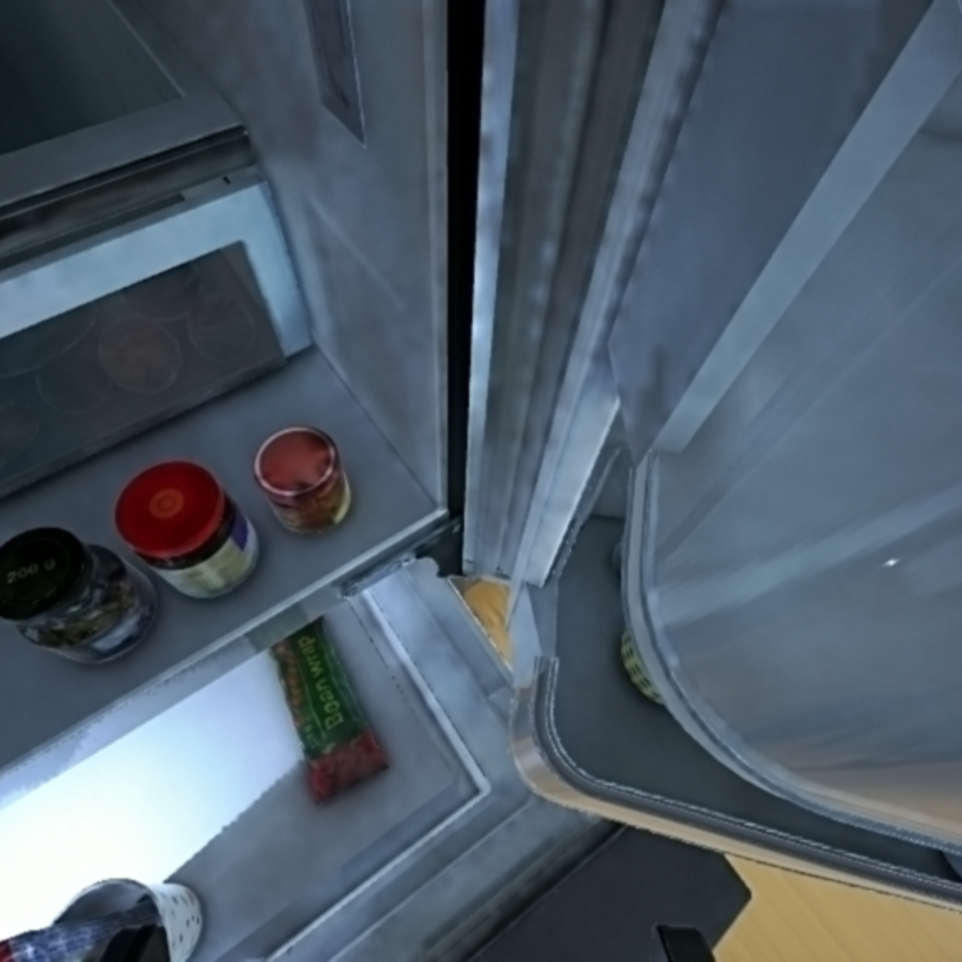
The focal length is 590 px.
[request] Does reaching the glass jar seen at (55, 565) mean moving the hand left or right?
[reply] Left, that's it.
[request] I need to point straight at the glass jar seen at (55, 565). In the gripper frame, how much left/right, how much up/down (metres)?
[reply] The gripper should go 0.231 m left and 0.048 m down.
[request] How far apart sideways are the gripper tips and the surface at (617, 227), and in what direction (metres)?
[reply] 0.044 m right, more or less.
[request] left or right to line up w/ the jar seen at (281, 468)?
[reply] Pretty sure it's left.
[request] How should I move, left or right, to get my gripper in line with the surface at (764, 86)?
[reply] Right, judging by the image.
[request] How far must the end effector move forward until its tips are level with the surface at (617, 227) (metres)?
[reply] 0.075 m ahead.
